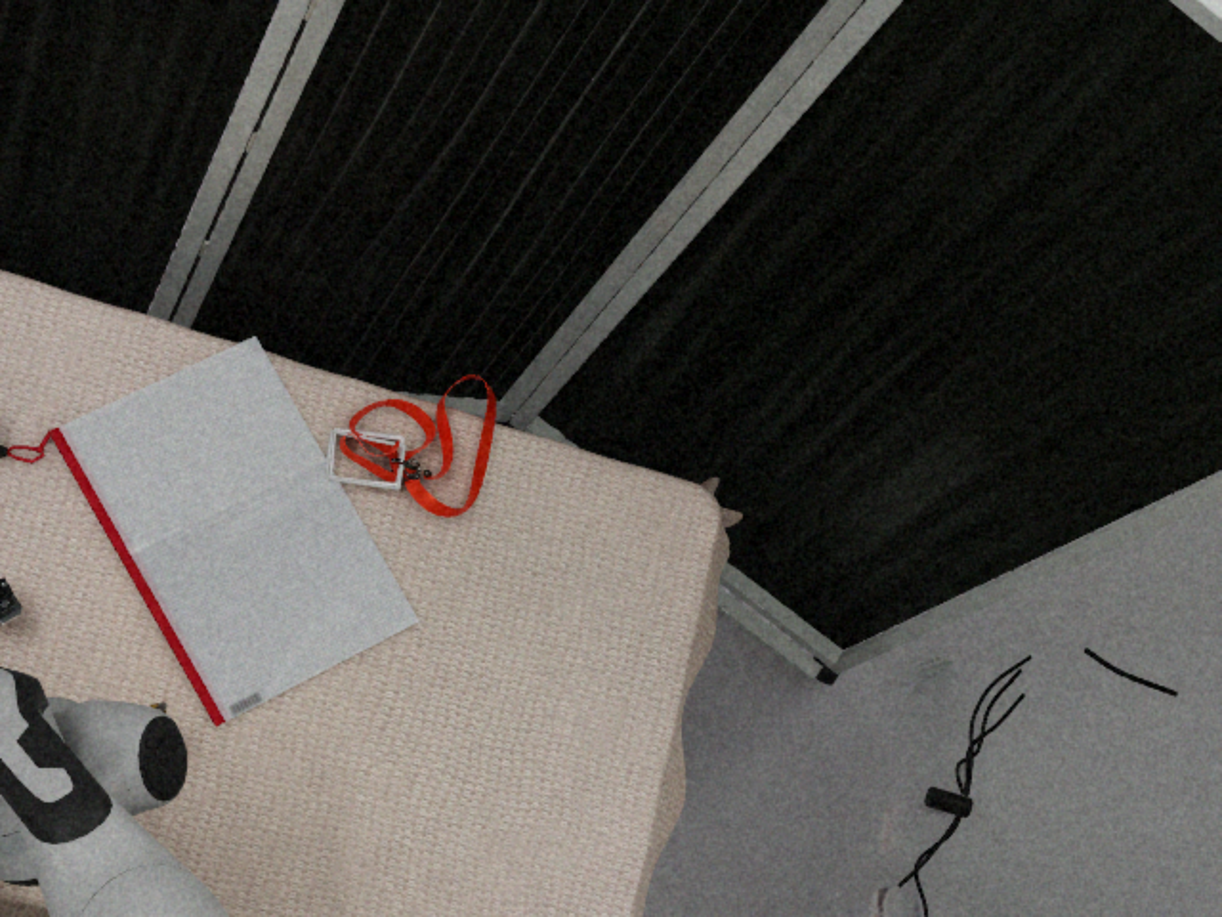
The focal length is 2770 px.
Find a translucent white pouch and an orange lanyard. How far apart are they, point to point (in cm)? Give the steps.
Translucent white pouch: pixel (228, 511), depth ≈ 265.5 cm
Orange lanyard: pixel (409, 470), depth ≈ 271.5 cm
Offset across the image ≈ 17.4 cm
Depth offset = 271.5 − 265.5 = 6.0 cm
Distance = √(offset across the image² + depth offset²) = √(17.4² + 6.0²) = 18.4 cm
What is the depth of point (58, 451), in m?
2.63
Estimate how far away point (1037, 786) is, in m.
3.66
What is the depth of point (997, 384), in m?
2.71
